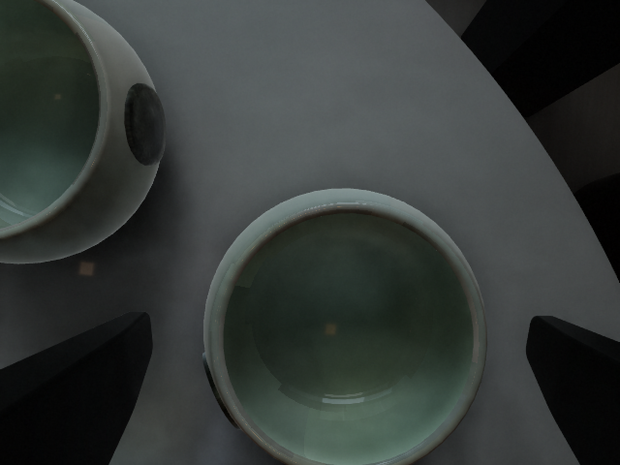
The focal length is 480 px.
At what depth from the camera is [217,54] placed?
142 mm

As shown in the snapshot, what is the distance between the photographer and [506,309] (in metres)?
0.139

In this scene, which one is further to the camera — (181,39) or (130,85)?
(181,39)

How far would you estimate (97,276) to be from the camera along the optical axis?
139 mm

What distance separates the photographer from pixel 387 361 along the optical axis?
13.3 cm

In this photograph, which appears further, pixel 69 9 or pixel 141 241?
pixel 141 241

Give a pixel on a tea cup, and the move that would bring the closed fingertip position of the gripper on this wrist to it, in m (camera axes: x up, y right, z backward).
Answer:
[340, 313], offset (0.001, 0.002, -0.026)

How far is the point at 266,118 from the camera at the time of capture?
0.141 meters

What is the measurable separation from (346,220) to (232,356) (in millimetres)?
46

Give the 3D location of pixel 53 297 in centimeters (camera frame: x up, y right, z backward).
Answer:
(-1.9, -7.5, -13.9)

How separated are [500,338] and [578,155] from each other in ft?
2.928

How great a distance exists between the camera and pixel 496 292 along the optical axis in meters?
0.140

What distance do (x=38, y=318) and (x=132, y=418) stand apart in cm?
4.0

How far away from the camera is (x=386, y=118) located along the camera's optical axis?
14.1 centimetres

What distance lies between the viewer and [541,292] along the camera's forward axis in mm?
140

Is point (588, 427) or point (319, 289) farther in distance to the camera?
point (319, 289)

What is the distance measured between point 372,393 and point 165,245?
7.2 cm

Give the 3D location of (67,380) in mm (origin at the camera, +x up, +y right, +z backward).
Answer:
(-23, -38, -75)
